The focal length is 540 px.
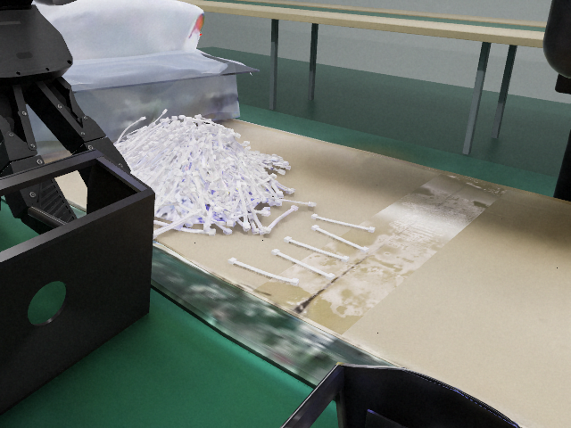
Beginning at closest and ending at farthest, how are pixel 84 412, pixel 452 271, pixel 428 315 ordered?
1. pixel 84 412
2. pixel 428 315
3. pixel 452 271

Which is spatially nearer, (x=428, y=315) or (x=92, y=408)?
(x=92, y=408)

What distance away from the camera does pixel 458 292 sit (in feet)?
1.523

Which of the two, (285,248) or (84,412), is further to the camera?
(285,248)

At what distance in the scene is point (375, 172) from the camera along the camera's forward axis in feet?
2.420

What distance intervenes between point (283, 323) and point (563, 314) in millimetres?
230

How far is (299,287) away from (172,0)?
2.211ft

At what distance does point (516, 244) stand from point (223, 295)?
308 mm

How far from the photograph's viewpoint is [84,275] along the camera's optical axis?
35.0 cm

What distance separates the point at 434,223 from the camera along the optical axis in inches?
23.34

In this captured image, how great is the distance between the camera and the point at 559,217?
0.622m

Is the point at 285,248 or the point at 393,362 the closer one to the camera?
the point at 393,362

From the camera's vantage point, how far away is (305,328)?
1.355 feet

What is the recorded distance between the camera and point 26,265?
0.304 m

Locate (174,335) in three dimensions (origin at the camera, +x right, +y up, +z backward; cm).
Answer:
(-8.4, -9.2, -41.0)

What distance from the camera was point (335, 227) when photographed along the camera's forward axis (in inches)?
22.57

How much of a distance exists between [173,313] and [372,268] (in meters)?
0.183

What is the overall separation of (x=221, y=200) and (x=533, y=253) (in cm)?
32.5

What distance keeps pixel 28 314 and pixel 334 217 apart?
0.318m

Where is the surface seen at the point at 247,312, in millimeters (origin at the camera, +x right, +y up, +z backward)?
(-30, -78, -429)

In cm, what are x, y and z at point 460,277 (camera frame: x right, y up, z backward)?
(15.8, -5.8, -48.8)

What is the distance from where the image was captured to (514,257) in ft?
1.732

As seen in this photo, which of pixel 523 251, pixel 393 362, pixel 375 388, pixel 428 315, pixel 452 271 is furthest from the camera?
pixel 523 251
